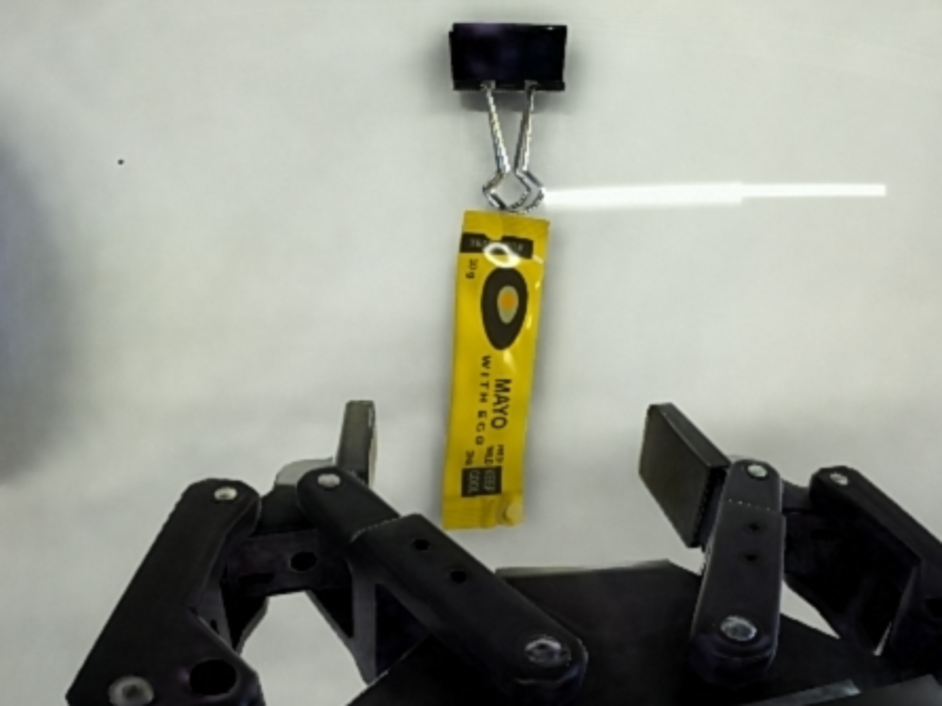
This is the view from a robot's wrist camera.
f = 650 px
For a straight-on approach to point (458,435), shift the end effector 0.010 metres to the left and 0.021 metres down.
Looking down the gripper's axis, the fingertips are behind the yellow condiment packet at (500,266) by 0.037 metres.
To bring the jaws onto the binder clip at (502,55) vertically in the wrist view, the gripper should travel 0.097 metres up.
Measured from the fingertips, point (500,468) is 0.047 metres away.
The axial distance from the jaws to the binder clip is 0.031 metres.
